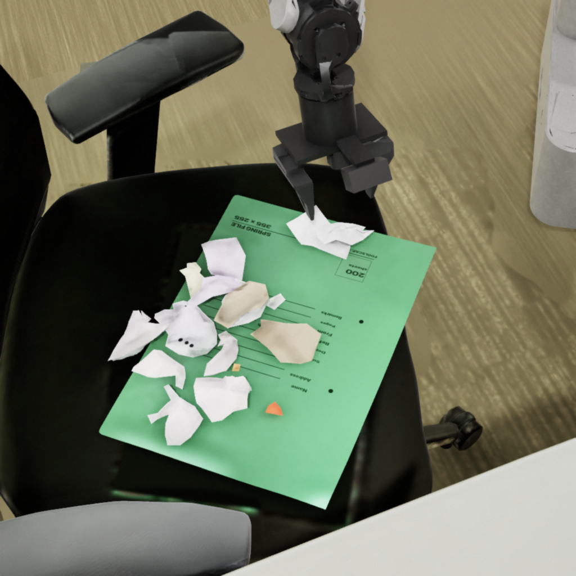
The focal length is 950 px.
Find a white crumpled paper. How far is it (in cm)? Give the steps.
Position in the image: (340, 230)
Endpoints: (316, 232), (368, 234)
Apparent size = sqrt((368 - 316)^2 + (234 - 232)^2) = 52 px
Real size: about 6.2 cm
Distance = focal length * real size / apparent size = 950 * 6.2 / 52 = 113.3 cm
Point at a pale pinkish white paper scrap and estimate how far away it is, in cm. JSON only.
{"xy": [226, 254], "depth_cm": 109.4}
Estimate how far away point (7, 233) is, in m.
1.04
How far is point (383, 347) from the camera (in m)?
1.02
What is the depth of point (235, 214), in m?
1.15
